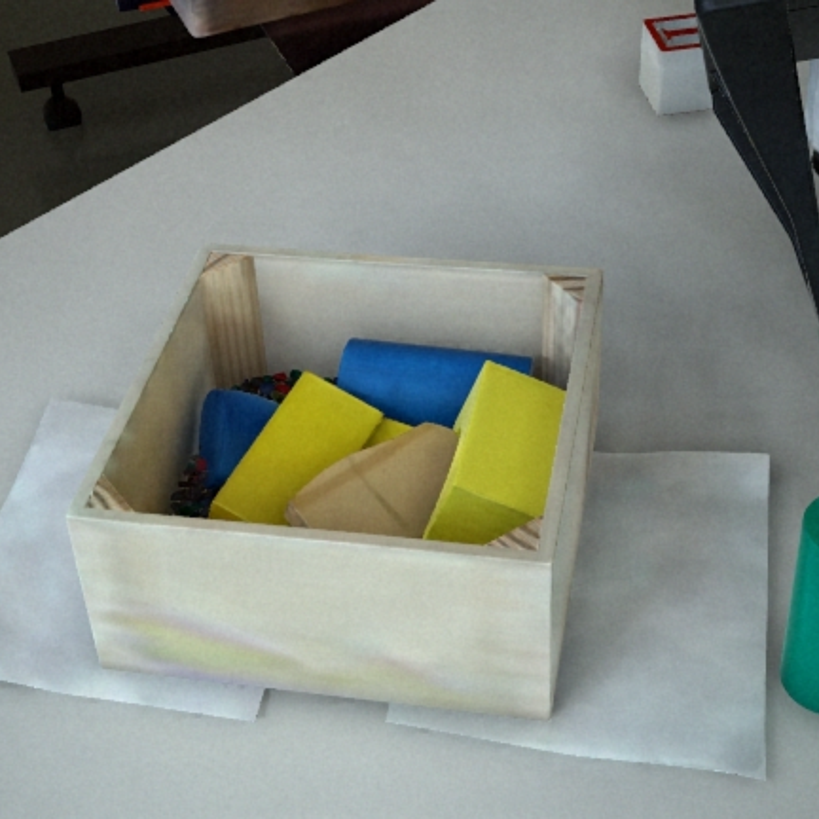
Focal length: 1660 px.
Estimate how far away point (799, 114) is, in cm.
42.3
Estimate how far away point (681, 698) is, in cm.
46.5
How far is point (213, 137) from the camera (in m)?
0.721
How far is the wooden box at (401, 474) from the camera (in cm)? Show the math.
Physical size ~ 13.7 cm
Opposite edges: (104, 439), (585, 496)
Size in pixels = sqrt((585 - 104)**2 + (496 - 439)**2) = 484 px
Distance from the camera = focal length * physical size / size in pixels = 1660 * 13.7 / 484 = 47.0 cm
